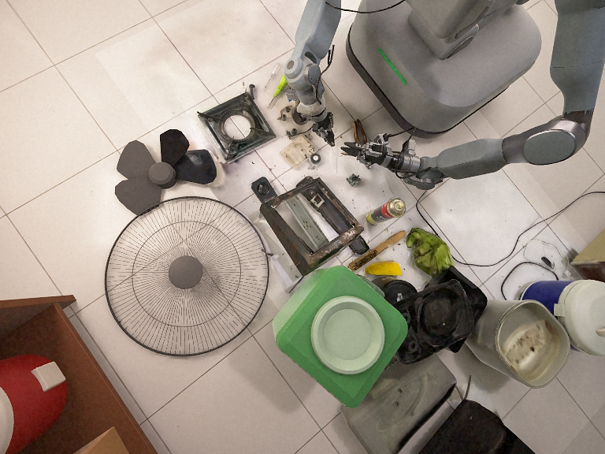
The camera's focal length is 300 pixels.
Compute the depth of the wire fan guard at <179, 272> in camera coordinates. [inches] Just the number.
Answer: 38.4
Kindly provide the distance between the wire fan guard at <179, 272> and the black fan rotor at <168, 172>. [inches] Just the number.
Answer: 13.8
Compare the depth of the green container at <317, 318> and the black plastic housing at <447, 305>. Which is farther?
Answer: black plastic housing
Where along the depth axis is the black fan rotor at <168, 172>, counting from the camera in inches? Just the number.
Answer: 41.2
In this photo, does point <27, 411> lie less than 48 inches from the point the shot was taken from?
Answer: Yep.
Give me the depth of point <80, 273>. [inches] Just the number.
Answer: 39.6
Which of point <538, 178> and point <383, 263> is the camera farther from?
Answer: point <538, 178>
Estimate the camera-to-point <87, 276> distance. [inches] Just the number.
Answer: 39.7
